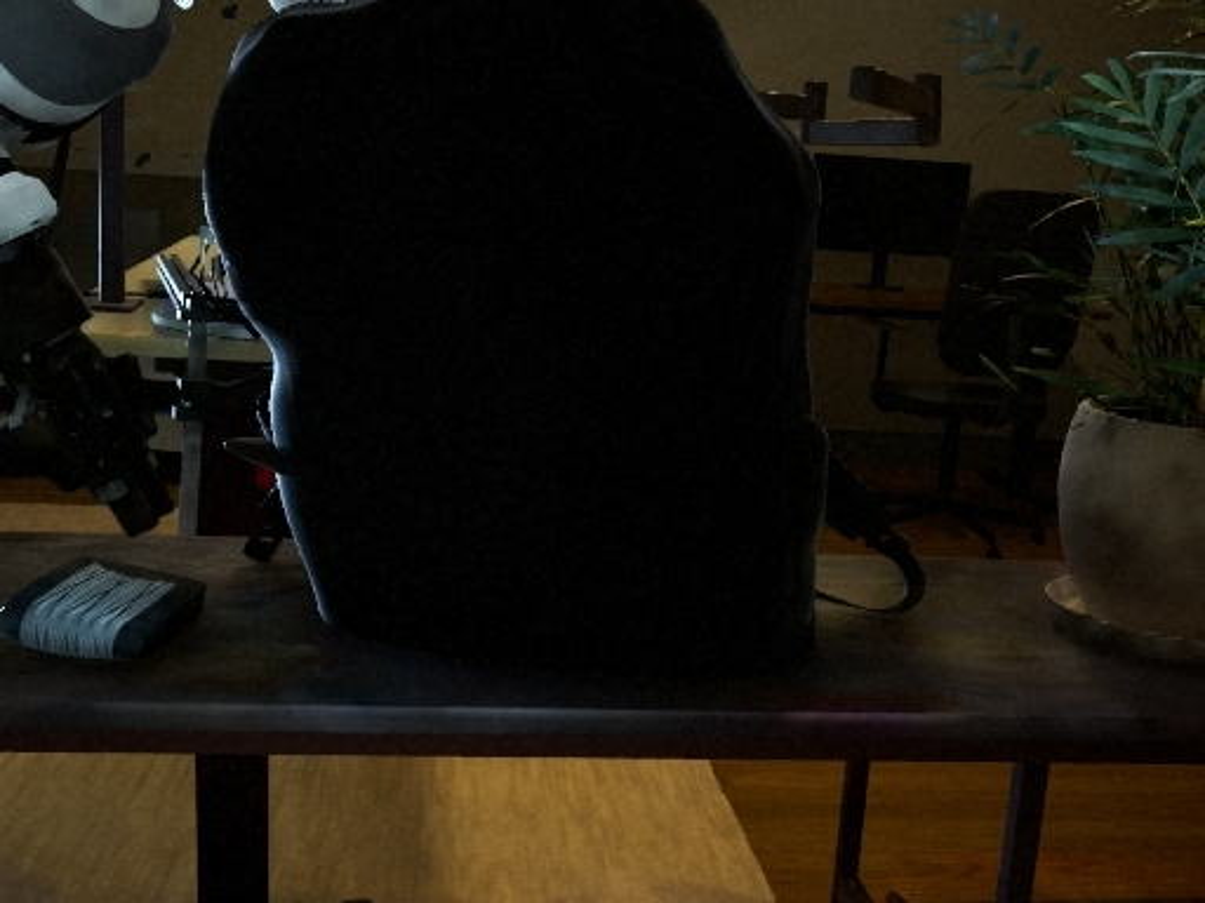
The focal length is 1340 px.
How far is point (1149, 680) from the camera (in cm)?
87.1
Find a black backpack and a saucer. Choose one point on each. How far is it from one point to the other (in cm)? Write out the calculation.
Black backpack: at (537, 224), depth ≈ 73.6 cm
Saucer: at (1137, 643), depth ≈ 90.9 cm
Gap across the image ≈ 47.4 cm
Depth gap = 90.9 - 73.6 = 17.3 cm
Straight-line distance = √(gap across the image² + depth gap²) = √(47.4² + 17.3²) = 50.5 cm
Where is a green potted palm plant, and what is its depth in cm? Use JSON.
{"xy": [1156, 215], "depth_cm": 90.4}
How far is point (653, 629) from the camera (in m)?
0.801
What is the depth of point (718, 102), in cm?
72.2
